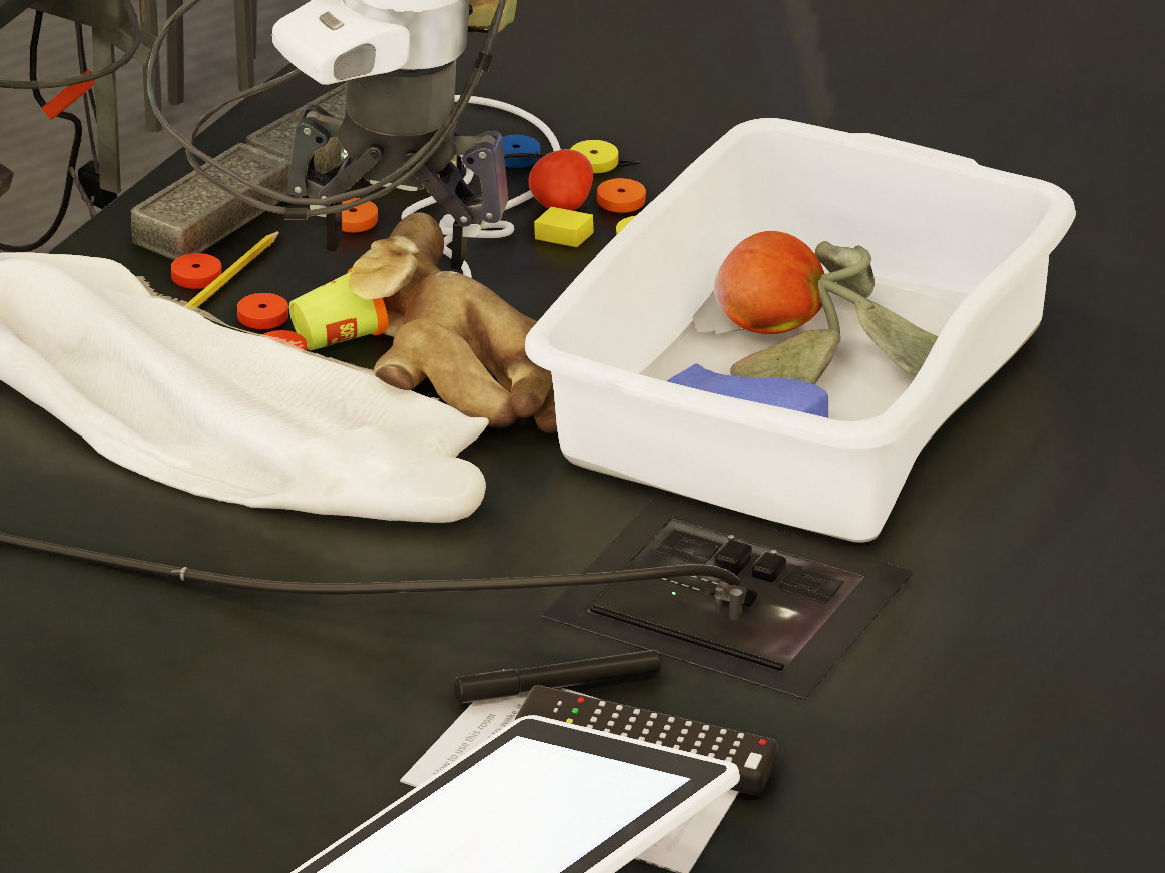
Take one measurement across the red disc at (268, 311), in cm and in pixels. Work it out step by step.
Real span: about 3.5 cm
Endpoints: (237, 311), (288, 311)
Span in pixels = 288 - 237 = 51 px
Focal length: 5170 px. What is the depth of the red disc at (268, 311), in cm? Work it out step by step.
Distance = focal length * real span / span in pixels = 5170 * 3.5 / 51 = 354.8 cm
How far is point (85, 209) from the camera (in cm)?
519.0
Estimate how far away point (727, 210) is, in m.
3.659
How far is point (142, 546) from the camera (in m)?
3.383
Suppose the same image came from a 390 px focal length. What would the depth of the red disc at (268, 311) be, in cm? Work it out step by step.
Distance = focal length * real span / span in pixels = 390 * 3.5 / 51 = 26.8 cm
